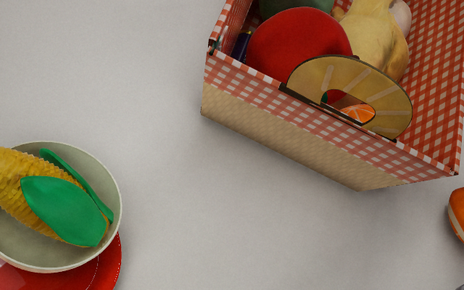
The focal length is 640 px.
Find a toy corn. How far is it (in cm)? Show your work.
Position in the image: (55, 193)
Edges: (26, 226), (70, 166)
Apparent span = √((70 − 26)² + (226 − 166)²) = 74 px
True span ≈ 4.1 cm
Distance from the camera = focal length × true span ÷ apparent span = 640 × 4.1 ÷ 74 = 35.5 cm
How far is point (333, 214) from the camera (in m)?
0.48
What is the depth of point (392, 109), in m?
0.39
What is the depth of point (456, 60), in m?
0.47
